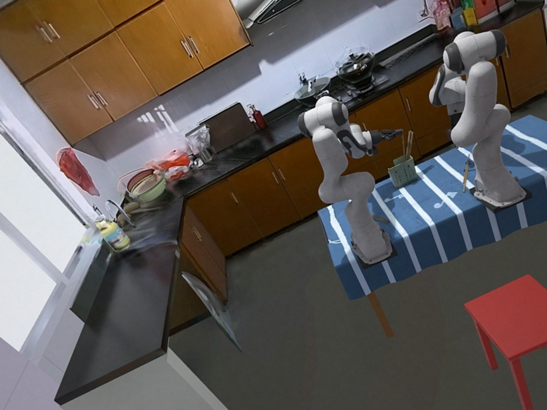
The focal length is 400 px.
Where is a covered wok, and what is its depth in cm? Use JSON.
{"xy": [350, 71], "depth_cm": 322.8}
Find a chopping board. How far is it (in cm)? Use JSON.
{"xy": [224, 131], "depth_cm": 366.4}
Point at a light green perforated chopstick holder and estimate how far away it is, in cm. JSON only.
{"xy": [399, 161], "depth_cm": 220.4}
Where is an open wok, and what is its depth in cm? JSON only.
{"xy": [307, 98], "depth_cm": 327.4}
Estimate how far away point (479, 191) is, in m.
1.85
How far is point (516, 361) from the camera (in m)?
1.48
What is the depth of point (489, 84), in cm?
149.5
